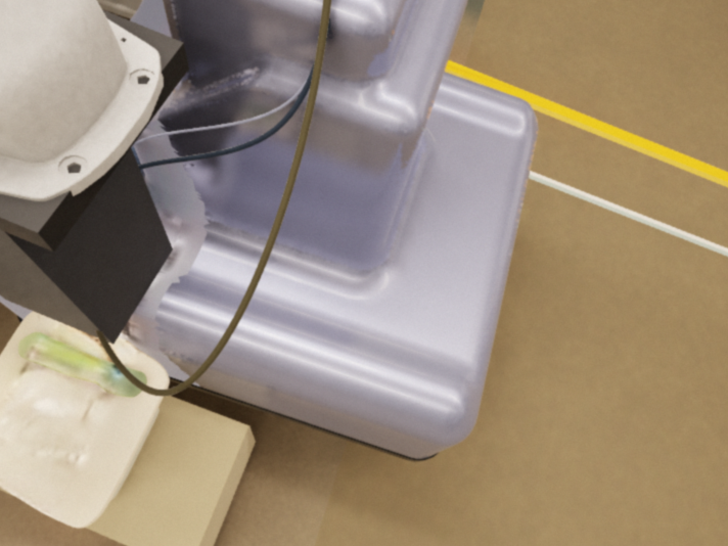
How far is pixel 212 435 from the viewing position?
81.2cm

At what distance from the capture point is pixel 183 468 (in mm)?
787

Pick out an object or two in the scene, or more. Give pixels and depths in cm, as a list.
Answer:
- off-white container [27,403]: 66.8 cm

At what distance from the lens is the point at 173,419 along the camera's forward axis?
2.671 ft

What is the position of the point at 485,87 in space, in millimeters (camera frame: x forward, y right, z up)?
(909, 203, 309)

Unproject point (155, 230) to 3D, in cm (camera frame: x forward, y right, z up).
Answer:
(63.8, -24.3, 4.9)

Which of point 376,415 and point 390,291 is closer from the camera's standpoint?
point 376,415

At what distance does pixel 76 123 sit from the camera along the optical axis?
332 mm

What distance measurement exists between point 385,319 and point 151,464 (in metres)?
0.41

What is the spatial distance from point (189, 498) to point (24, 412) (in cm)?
25.0

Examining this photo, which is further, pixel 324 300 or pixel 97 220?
pixel 324 300

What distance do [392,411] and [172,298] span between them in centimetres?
31.2

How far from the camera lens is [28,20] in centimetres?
29.7

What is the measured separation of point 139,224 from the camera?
0.59 meters

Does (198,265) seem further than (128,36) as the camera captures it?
Yes

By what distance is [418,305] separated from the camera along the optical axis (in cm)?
74.5

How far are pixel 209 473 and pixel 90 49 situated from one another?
24.92 inches

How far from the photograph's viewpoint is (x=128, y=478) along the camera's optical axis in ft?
2.54
